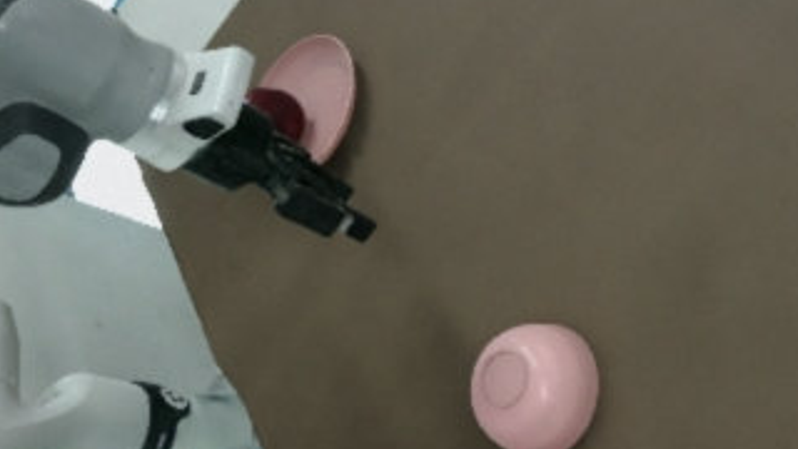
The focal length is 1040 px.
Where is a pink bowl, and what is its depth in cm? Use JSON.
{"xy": [542, 392], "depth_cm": 85.3}
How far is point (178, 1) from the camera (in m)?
1.61
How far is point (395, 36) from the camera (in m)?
1.22
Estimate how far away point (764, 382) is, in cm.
78.5
